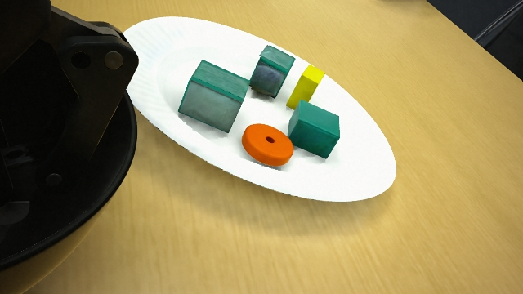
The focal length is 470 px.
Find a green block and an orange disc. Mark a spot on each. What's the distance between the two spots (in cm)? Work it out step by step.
Green block: pixel (203, 101), depth ≈ 31.6 cm
Orange disc: pixel (261, 148), depth ≈ 31.5 cm
Offset in the image plane ≈ 5.0 cm
Depth offset = 31.6 − 31.5 = 0.1 cm
Straight-line distance = √(offset in the image plane² + depth offset²) = √(5.0² + 0.1²) = 5.0 cm
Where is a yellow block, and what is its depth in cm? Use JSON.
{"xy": [312, 81], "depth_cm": 37.6}
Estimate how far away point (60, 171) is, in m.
0.161
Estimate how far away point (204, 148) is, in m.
0.275
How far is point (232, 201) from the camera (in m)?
0.281
